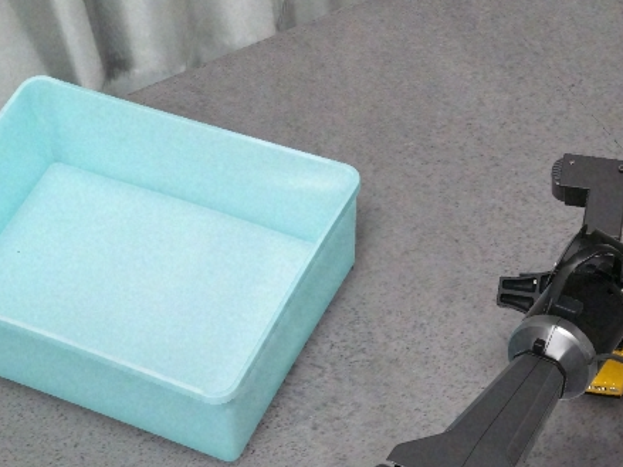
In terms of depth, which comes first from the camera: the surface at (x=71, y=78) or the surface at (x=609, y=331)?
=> the surface at (x=609, y=331)
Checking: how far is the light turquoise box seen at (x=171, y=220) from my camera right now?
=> 1.5 m
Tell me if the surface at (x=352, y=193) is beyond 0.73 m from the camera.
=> yes
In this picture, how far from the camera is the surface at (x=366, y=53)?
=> 1.6 m
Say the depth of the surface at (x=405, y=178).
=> 1.5 m
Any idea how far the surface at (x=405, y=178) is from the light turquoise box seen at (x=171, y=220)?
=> 0.2 m
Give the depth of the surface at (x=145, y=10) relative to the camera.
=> 1.6 m
